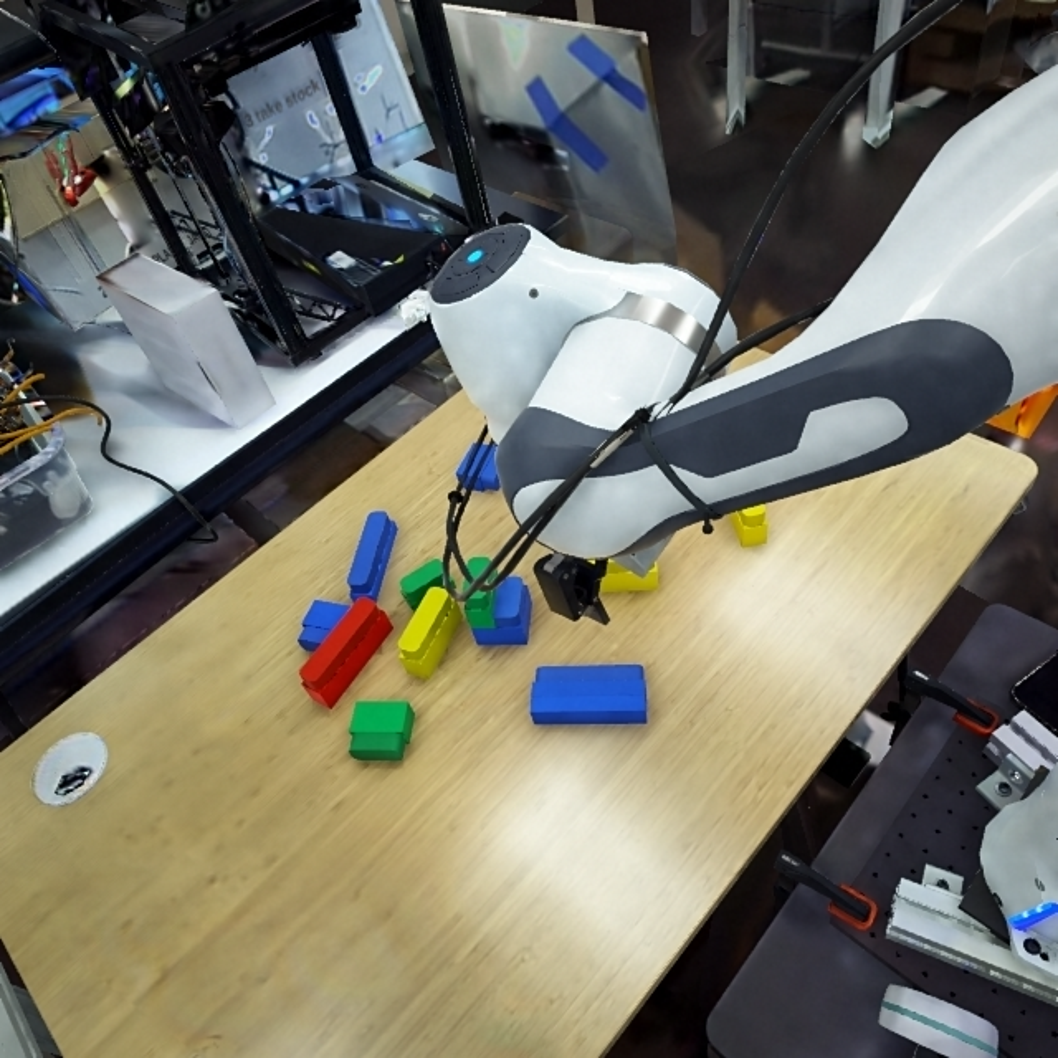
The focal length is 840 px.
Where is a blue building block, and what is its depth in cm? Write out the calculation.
Location: (632, 710)
Edge pixels: (531, 709), (646, 709)
Span in the image = 646 − 531 = 115 px
Actual span ≈ 12.6 cm
Distance = focal length × actual span ÷ span in the image = 840 × 12.6 ÷ 115 = 92.0 cm
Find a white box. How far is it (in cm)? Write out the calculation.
Location: (197, 371)
Edge pixels: (136, 253), (247, 424)
Span in the image = √((247 − 136)² + (424 − 253)²) = 204 px
Actual span ≈ 29.0 cm
Distance = focal length × actual span ÷ span in the image = 840 × 29.0 ÷ 204 = 119.4 cm
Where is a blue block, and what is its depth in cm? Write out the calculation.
Location: (627, 686)
Edge pixels: (532, 681), (644, 679)
Span in the image = √((644 − 532)² + (681 − 679)²) = 112 px
Actual span ≈ 12.5 cm
Distance = focal length × actual span ÷ span in the image = 840 × 12.5 ÷ 112 = 93.8 cm
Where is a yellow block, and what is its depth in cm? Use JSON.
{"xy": [427, 653], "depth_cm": 98.4}
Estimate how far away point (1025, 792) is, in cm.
80.0
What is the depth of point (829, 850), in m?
0.862
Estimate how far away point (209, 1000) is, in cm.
81.2
